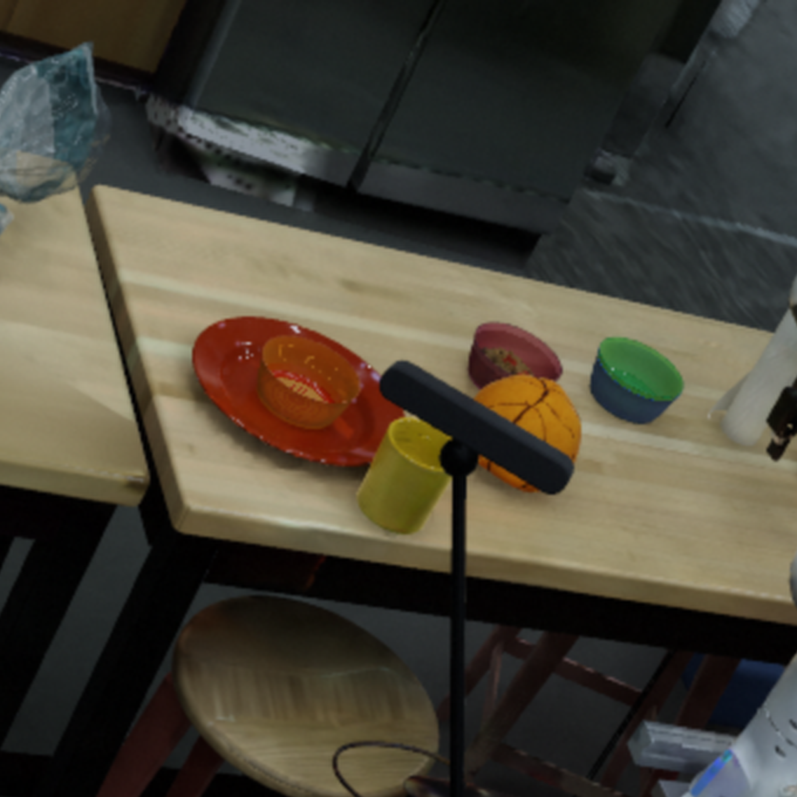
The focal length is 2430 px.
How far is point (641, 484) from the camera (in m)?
2.95
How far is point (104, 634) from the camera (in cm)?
383.2
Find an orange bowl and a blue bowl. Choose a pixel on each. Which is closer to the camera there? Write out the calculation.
Orange bowl: pixel (301, 397), depth ≈ 267.5 cm
Blue bowl: pixel (629, 402), depth ≈ 302.5 cm
Comparison: 267.5 < 302.5
Answer: orange bowl
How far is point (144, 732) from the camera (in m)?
2.86
